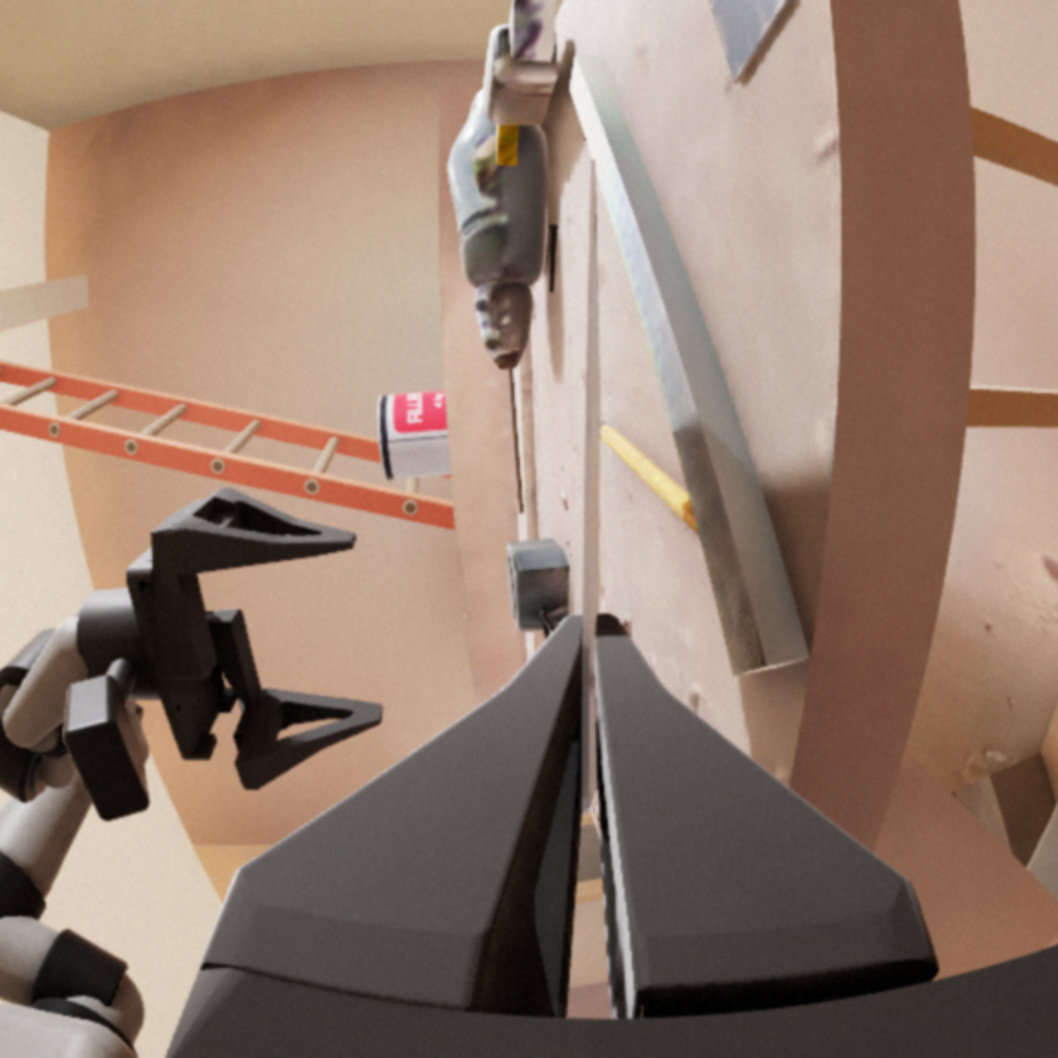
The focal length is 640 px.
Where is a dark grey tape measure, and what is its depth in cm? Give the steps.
Pixel: (537, 588)
Opposite edges: (538, 540), (538, 630)
Size in the image = 630 - 540 = 90 px
Physical size ≈ 7.3 cm
Distance from the camera = focal length × physical size / size in the image = 640 × 7.3 / 90 = 51.9 cm
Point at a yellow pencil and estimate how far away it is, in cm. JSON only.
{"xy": [643, 463], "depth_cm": 24.8}
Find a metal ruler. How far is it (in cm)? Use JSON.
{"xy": [689, 405], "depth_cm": 17.6}
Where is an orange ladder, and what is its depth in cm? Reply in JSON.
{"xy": [412, 506], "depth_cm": 146.3}
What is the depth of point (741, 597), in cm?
15.5
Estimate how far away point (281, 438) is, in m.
1.655
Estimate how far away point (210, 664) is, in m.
0.249
